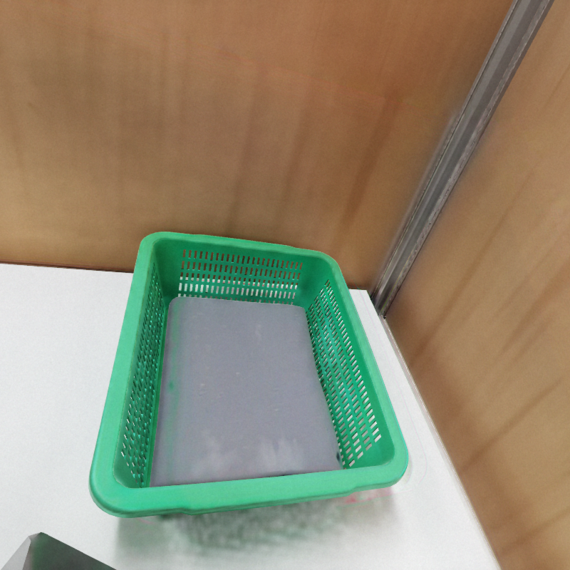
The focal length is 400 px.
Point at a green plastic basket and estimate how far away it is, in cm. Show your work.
Pixel: (140, 352)
Edge pixels: (111, 376), (377, 366)
Size in pixels = sqrt((377 - 111)^2 + (376 - 366)^2) = 266 px
Actual size: about 26.5 cm
Distance from the camera = focal length * actual size / size in pixels = 400 * 26.5 / 266 = 39.8 cm
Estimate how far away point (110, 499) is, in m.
0.282
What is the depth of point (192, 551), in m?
0.364
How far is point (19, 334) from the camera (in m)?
0.471
